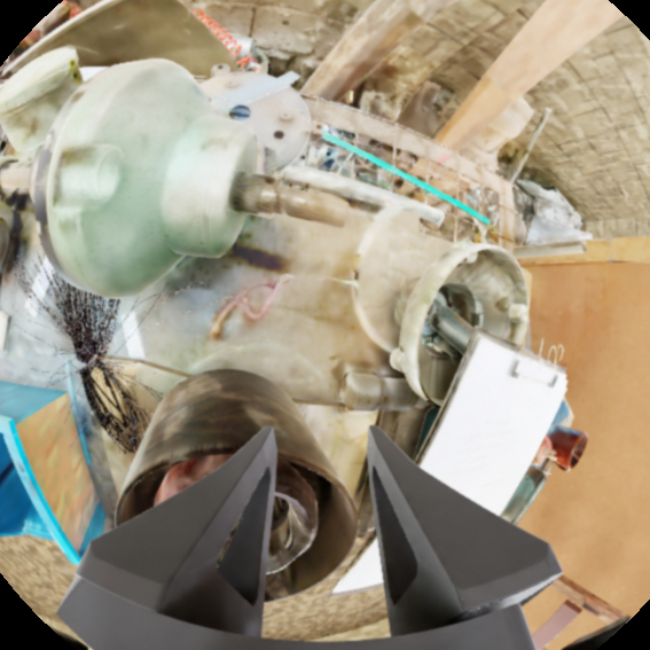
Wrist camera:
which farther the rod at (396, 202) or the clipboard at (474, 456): the rod
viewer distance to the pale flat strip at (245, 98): 0.225 metres
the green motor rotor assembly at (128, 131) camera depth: 0.090 metres
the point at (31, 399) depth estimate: 0.154 metres
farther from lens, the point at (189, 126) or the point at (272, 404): the point at (272, 404)
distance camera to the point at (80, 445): 0.208 metres
